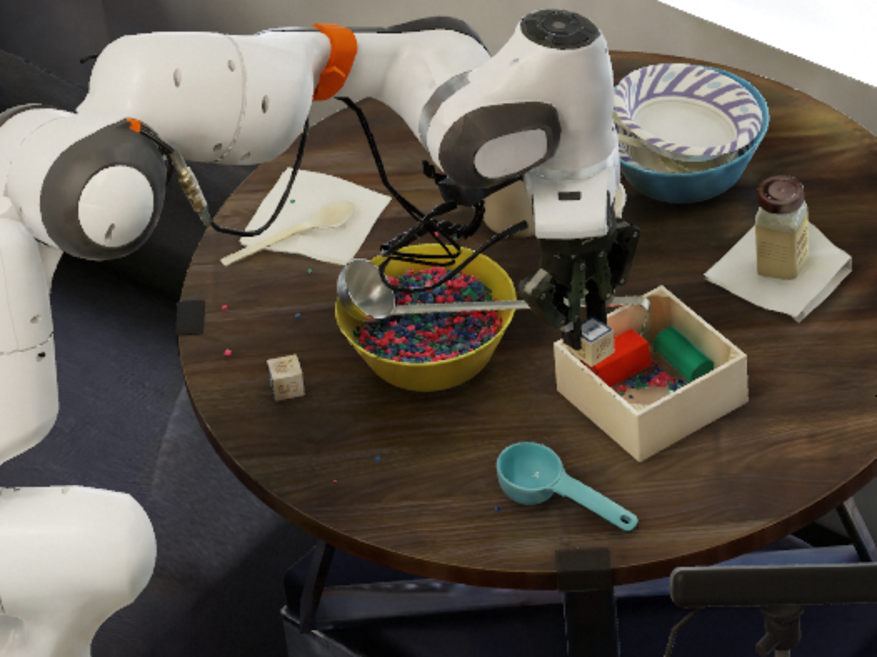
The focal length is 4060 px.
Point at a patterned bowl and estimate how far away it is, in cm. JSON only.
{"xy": [646, 104], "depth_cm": 414.6}
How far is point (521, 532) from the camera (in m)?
3.793
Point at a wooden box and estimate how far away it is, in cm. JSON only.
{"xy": [637, 429], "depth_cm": 381.7}
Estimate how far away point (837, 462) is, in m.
3.823
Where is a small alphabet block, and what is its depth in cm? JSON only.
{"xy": [599, 339], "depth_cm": 376.9}
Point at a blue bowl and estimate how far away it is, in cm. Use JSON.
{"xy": [704, 189], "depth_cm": 408.0}
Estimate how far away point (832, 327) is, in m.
3.960
